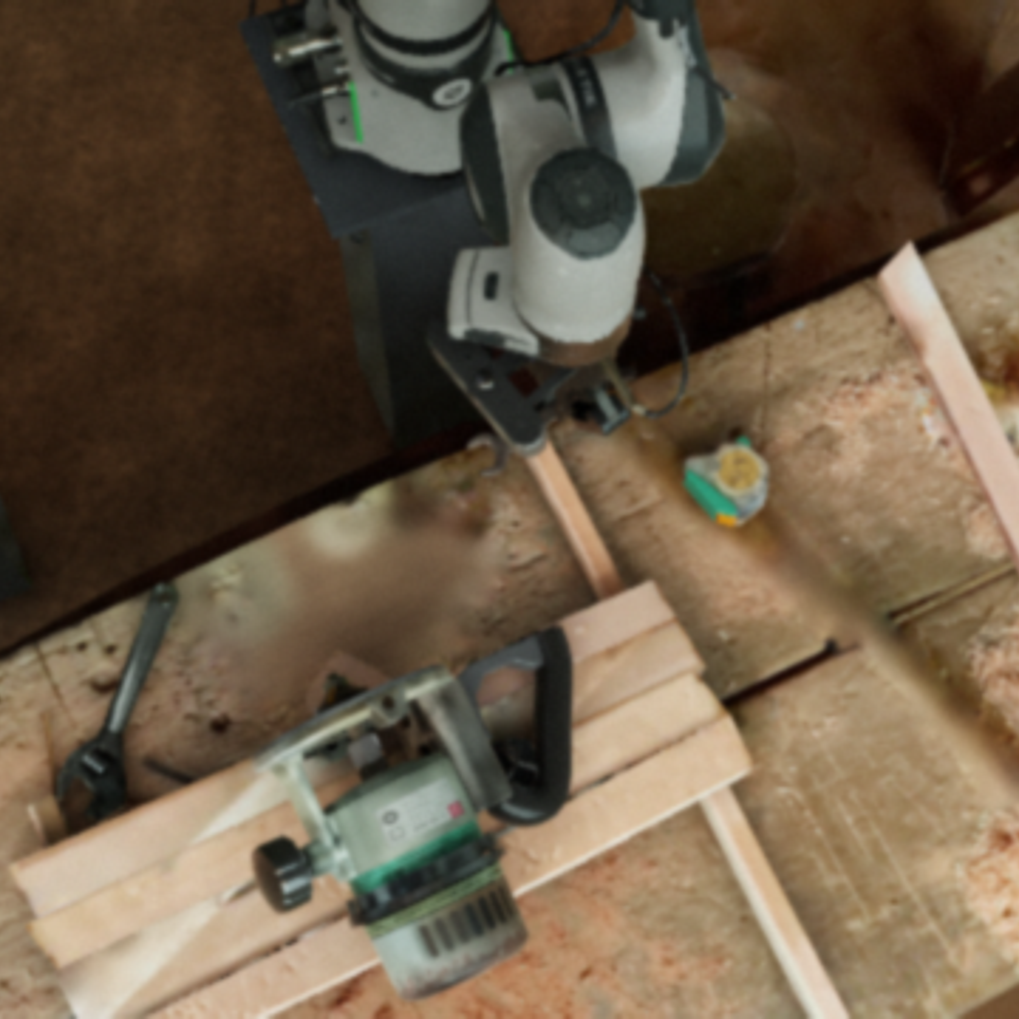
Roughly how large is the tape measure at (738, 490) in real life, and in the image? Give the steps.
True size ≈ 6.6 cm
Edge pixels: (706, 453), (757, 512)
Apparent size = √((757 − 706)² + (512 − 453)²) = 78 px
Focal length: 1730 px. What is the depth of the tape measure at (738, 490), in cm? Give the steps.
Depth = focal length × true size / apparent size = 1730 × 6.6 / 78 = 146.4 cm
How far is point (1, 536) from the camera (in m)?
2.029
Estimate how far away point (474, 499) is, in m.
1.477
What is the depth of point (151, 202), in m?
2.339
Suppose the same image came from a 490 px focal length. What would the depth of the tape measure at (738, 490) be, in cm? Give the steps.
Depth = focal length × true size / apparent size = 490 × 6.6 / 78 = 41.5 cm
